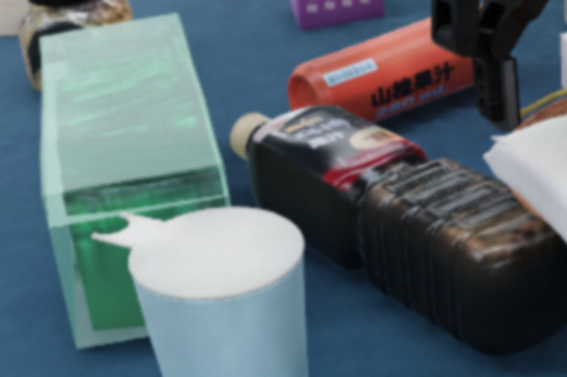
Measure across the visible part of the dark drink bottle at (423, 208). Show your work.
Physical size ≈ 7.9 cm
Edge pixels: (375, 287), (453, 161)
Size in pixels = sqrt((453 - 375)^2 + (287 - 161)^2) = 148 px
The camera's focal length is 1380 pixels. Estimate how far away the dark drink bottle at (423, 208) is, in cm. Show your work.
Distance from the camera = focal length * physical size / size in pixels = 1380 * 7.9 / 148 = 73.7 cm
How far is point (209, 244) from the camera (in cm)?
62.6
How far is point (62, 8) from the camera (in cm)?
105.2
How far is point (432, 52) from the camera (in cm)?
93.3
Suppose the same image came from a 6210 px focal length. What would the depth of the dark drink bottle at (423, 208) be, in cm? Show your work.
Distance from the camera = focal length * physical size / size in pixels = 6210 * 7.9 / 148 = 331.5 cm
